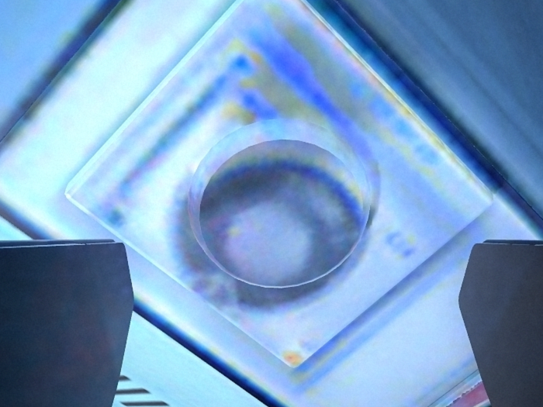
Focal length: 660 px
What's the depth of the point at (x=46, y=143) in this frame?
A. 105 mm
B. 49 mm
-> A. 105 mm
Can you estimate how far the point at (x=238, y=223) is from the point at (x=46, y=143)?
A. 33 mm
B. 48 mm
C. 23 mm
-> A. 33 mm
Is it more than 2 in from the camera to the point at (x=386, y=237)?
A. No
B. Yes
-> B. Yes
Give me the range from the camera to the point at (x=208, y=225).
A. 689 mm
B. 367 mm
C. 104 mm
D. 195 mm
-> C. 104 mm
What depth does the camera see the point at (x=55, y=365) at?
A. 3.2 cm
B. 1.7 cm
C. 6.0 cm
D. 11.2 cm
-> C. 6.0 cm
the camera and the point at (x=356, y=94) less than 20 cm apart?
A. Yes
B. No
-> A. Yes
